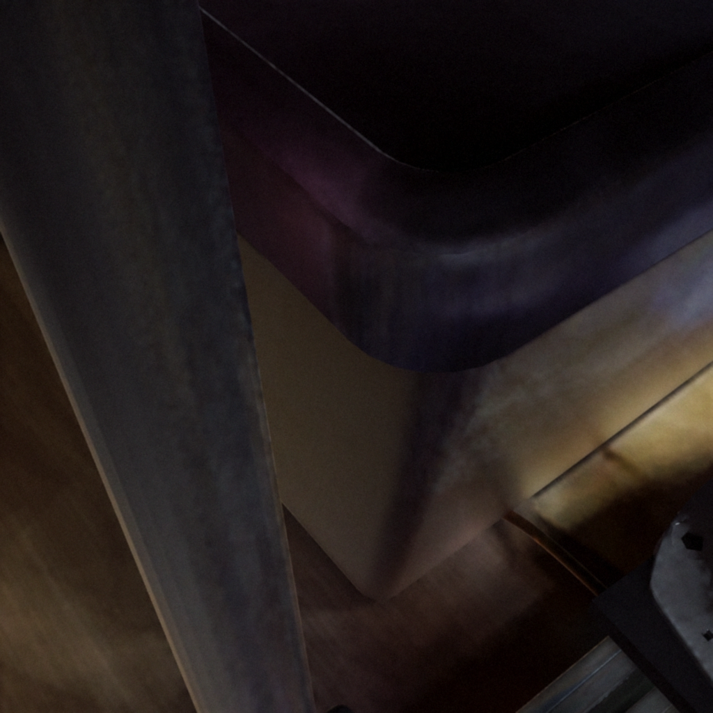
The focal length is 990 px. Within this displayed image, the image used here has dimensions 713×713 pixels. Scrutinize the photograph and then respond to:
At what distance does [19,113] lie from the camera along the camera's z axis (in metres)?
0.10

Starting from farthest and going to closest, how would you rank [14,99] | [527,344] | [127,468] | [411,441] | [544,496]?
[544,496]
[411,441]
[527,344]
[127,468]
[14,99]

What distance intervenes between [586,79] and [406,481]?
123 mm

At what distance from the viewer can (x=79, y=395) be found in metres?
0.14

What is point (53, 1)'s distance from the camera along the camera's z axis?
0.09 m

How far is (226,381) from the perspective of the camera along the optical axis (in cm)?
14.0

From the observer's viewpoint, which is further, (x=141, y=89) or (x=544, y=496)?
(x=544, y=496)

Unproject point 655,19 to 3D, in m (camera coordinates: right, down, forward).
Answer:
(0.072, -0.081, 0.238)

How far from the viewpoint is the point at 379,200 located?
6.95 inches

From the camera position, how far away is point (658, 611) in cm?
34.3

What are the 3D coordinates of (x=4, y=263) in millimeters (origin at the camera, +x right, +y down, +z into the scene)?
(-192, -51, 542)

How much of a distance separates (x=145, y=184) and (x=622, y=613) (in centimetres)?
28.3

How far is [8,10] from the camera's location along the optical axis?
0.296ft

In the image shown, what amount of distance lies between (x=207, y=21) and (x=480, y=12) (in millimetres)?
68

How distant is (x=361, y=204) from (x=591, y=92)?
7.4 centimetres

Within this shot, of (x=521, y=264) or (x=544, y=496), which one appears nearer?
(x=521, y=264)

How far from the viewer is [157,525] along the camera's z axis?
0.16 metres

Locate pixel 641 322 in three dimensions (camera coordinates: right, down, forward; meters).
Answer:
(0.086, -0.010, 0.297)

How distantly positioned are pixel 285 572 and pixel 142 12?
0.402 feet

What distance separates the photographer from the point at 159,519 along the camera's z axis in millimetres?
158

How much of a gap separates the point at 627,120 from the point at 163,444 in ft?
0.36

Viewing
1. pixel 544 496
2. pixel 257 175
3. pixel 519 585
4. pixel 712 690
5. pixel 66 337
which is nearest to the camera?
pixel 66 337

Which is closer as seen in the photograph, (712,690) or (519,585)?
(712,690)
